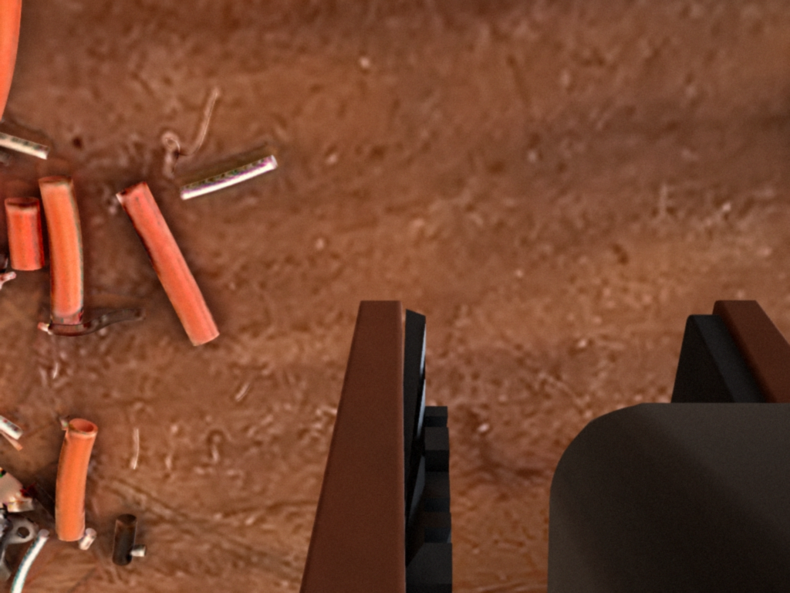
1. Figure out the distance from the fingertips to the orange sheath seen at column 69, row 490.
approximately 19.7cm
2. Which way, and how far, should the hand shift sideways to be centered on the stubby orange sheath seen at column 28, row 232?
10.9cm left
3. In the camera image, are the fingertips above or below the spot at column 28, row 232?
below
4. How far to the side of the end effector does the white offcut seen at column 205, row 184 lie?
6.3cm left
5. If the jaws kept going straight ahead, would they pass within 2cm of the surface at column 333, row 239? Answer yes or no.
no
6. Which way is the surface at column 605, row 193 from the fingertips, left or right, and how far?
3.4cm right
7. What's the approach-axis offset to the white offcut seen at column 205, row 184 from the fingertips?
approximately 13.2cm
